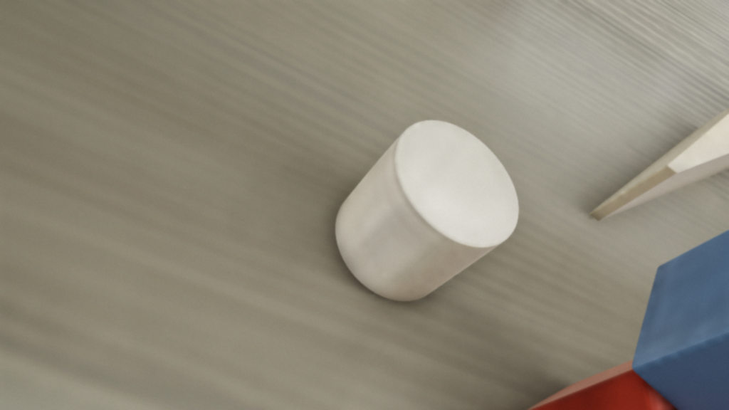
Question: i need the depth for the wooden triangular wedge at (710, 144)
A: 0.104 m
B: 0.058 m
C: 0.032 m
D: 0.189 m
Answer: D

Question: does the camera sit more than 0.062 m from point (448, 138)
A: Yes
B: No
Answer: A

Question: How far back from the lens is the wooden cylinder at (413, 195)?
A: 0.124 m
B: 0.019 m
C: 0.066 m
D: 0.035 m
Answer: A

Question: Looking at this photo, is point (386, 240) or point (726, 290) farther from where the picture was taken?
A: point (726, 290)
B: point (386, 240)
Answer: B

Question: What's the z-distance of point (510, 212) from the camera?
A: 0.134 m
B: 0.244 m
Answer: A

